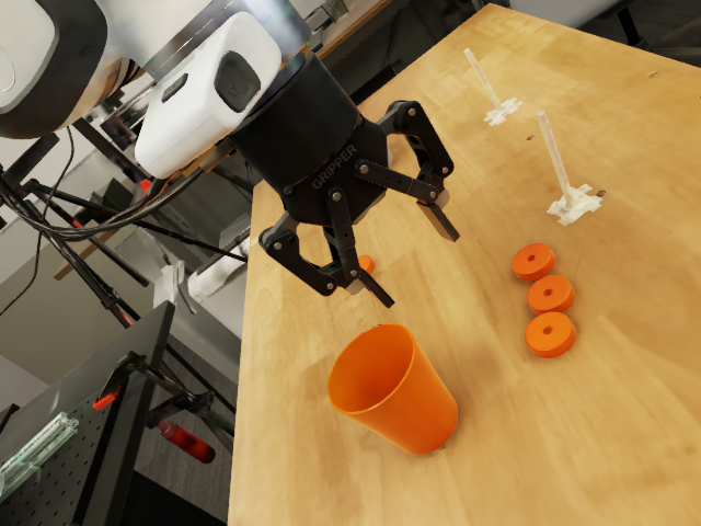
Q1. Guess how far the taped stick at pixel (575,209) is from the lens. In inches, please.
A1. 19.4 inches

Q2. The spot at pixel (424,262) or the spot at pixel (629,486), farther from camera?
A2. The spot at pixel (424,262)

Q3. delta depth the orange disc at pixel (540,264) vs the orange cup at pixel (403,385), in inches?
A3. 3.9 inches

Q4. Could you estimate how far the spot at pixel (605,351) is from the camera, in inches?
A4. 14.9 inches

Q5. Now find how far the taped stick at pixel (575,209) is from the orange disc at pixel (540,264). In inches, please.
A5. 2.9 inches

